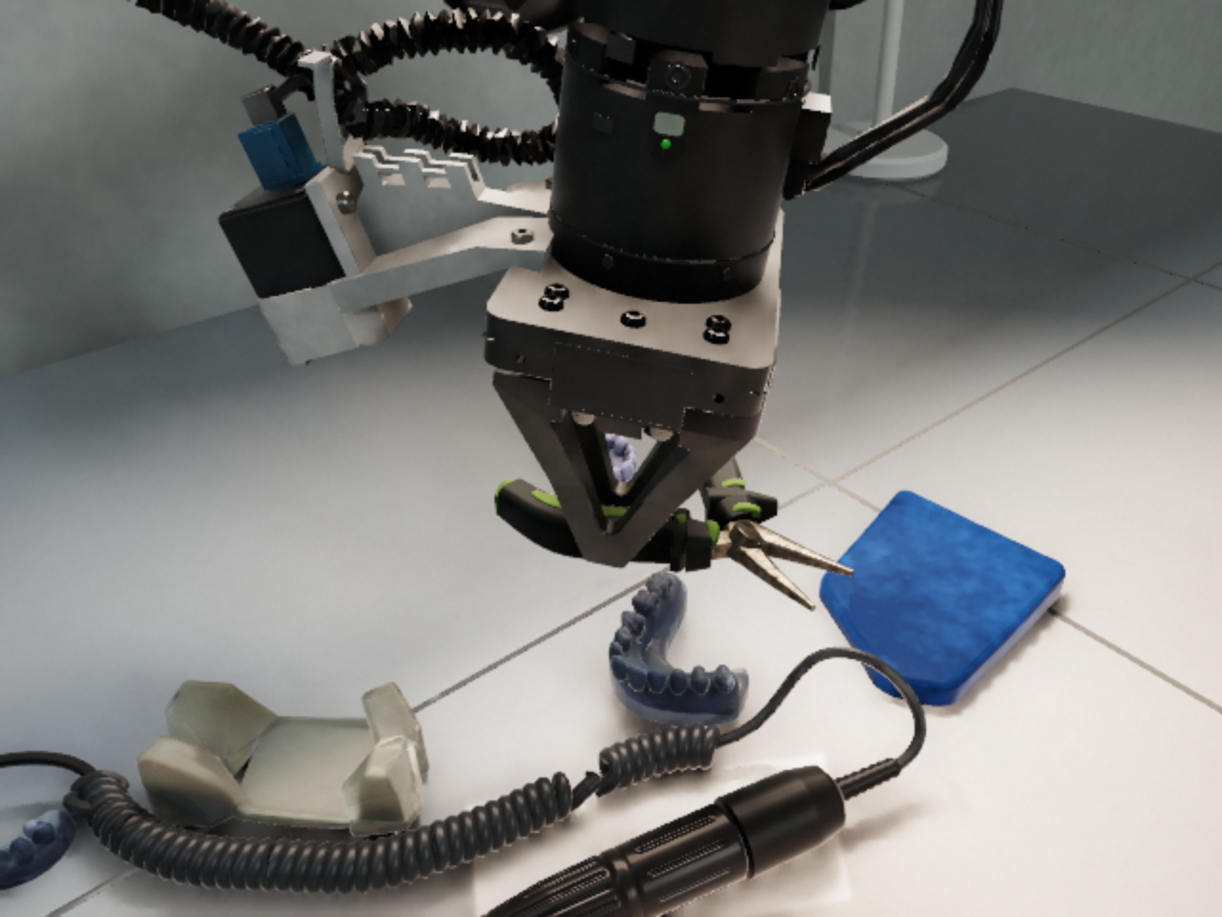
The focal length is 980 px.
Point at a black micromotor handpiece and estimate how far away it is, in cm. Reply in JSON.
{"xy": [757, 837], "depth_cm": 28.9}
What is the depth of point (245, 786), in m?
0.321
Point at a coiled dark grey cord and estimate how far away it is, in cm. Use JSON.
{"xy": [457, 843], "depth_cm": 29.8}
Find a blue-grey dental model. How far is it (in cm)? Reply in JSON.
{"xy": [659, 702], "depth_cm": 34.6}
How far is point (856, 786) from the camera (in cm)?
31.1
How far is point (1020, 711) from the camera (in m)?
0.357
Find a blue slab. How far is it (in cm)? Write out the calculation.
Position in the image: (972, 608)
Opposite edges: (867, 527), (1007, 651)
Apparent size = √((1007 − 867)² + (651 − 527)²) = 187 px
Real size ≈ 7.9 cm
Depth = focal length × real size / apparent size = 980 × 7.9 / 187 = 41.4 cm
